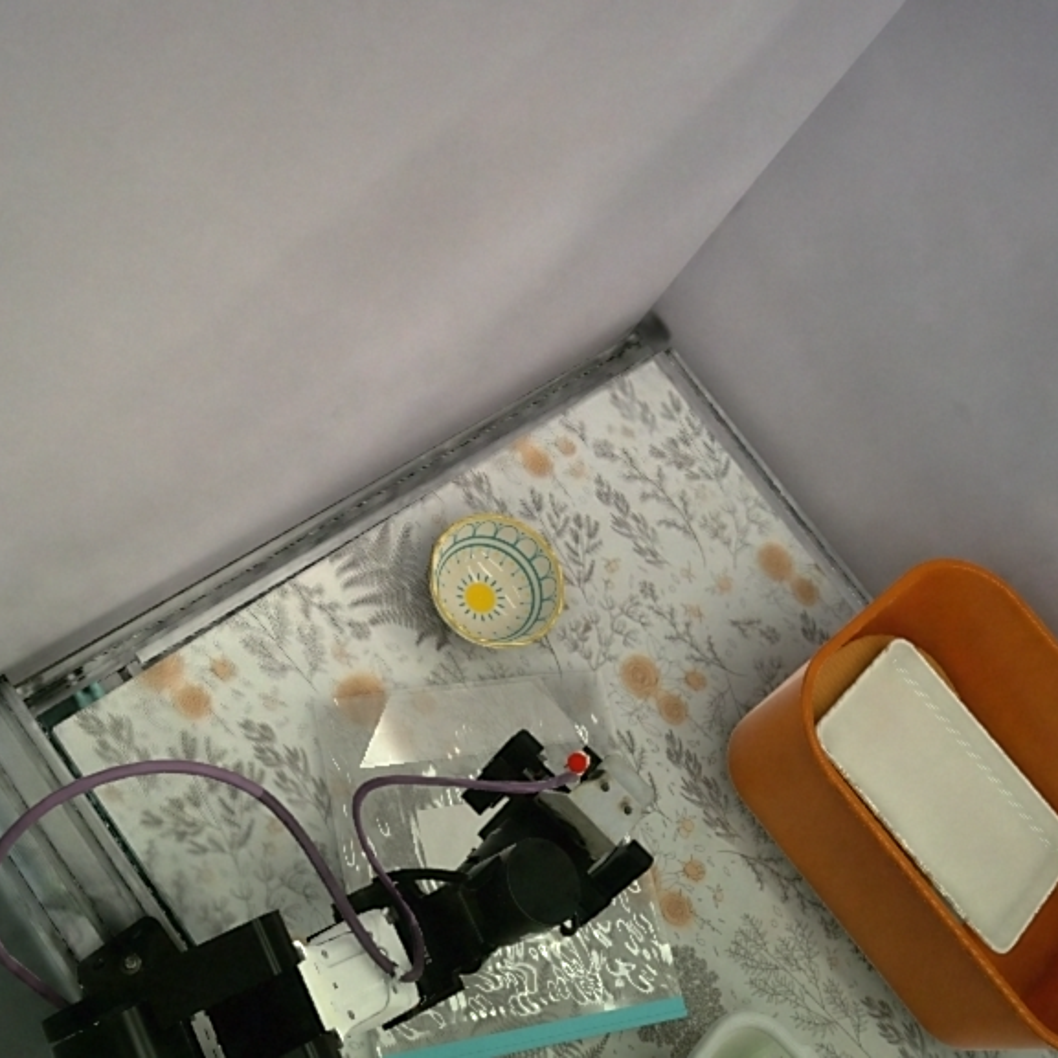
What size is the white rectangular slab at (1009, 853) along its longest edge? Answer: roughly 0.25 m
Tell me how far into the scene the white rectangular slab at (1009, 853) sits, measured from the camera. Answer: roughly 1.26 m
